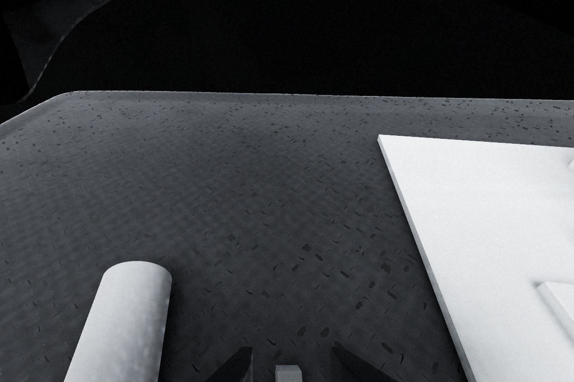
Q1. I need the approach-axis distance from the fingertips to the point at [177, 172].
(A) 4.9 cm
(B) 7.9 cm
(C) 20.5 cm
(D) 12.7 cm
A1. (D) 12.7 cm

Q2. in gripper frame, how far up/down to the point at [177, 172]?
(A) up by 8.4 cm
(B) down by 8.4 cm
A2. (A) up by 8.4 cm

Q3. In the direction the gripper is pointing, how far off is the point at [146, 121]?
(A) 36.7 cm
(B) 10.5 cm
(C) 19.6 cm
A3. (C) 19.6 cm

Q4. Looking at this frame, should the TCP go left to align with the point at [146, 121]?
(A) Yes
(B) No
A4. (A) Yes

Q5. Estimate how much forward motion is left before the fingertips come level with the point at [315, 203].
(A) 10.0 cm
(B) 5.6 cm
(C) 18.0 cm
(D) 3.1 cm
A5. (A) 10.0 cm

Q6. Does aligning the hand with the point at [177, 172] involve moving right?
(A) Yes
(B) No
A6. (B) No

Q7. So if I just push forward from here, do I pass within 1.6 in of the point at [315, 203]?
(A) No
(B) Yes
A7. (A) No

